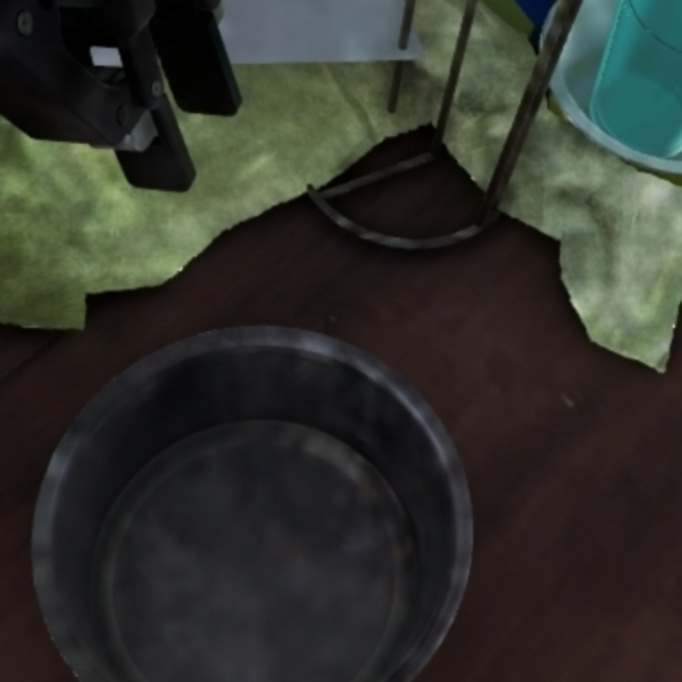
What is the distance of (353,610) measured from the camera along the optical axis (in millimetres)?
498

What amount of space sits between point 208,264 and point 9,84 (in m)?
0.282

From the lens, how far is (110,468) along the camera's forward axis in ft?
1.584

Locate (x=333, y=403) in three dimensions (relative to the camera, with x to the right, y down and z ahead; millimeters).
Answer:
(-2, 25, 497)

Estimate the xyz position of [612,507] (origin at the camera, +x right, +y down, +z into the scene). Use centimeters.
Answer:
(12.3, 7.5, 53.3)

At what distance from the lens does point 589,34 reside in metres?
0.618

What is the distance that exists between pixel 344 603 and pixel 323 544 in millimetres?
26

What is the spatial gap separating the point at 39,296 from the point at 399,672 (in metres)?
0.245

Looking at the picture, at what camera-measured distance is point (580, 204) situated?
22.54 inches

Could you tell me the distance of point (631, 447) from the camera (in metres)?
0.546

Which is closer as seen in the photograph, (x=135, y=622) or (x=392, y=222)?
(x=135, y=622)

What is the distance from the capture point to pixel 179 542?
0.506 meters

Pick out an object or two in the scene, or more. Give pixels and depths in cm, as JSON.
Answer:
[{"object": "metal pot", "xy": [257, 578], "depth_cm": 50.1}]

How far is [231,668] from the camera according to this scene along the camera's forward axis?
0.486 metres

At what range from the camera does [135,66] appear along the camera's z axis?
0.324 metres

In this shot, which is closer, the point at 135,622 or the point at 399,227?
the point at 135,622

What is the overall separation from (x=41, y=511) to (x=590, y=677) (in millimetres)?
234
